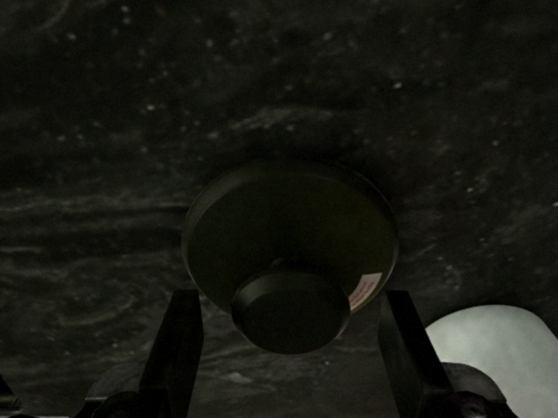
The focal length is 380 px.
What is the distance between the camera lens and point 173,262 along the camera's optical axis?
166 mm

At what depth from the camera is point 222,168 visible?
14.0cm

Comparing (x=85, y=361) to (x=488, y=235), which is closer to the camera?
(x=488, y=235)

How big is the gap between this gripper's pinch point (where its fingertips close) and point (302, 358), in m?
0.09

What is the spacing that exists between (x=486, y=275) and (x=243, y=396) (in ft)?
0.49

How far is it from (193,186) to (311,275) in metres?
0.06

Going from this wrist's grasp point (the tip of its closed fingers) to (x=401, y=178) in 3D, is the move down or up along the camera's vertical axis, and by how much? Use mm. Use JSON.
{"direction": "up", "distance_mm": 43}

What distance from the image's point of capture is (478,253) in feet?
0.53

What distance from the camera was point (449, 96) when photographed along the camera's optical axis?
0.407 ft

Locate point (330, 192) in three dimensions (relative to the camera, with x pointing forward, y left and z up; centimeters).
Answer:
(12.3, -1.7, 0.5)

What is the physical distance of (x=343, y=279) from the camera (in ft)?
0.46

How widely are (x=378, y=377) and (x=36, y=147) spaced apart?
0.650 ft

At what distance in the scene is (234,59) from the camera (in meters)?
0.12

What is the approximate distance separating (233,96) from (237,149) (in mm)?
19

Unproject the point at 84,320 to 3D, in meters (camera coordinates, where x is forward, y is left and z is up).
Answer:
(0.189, 0.096, -0.055)

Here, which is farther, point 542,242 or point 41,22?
point 542,242

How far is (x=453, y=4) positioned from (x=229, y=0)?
0.209 feet

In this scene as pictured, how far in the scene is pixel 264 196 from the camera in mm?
123

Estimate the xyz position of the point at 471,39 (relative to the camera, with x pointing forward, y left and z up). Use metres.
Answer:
(0.114, -0.057, 0.050)

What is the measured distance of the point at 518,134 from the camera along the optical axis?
13.1cm

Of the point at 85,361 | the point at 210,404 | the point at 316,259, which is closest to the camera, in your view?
the point at 316,259

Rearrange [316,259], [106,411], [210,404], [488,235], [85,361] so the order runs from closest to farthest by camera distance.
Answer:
[106,411]
[316,259]
[488,235]
[85,361]
[210,404]

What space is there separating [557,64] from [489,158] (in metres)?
0.03

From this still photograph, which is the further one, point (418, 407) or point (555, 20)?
point (555, 20)

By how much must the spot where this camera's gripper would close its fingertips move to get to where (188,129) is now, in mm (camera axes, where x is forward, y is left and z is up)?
(4, 35, 59)

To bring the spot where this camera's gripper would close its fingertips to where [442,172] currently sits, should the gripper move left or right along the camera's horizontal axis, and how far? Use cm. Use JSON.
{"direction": "right", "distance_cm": 5.6}

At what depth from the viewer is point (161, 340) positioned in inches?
3.88
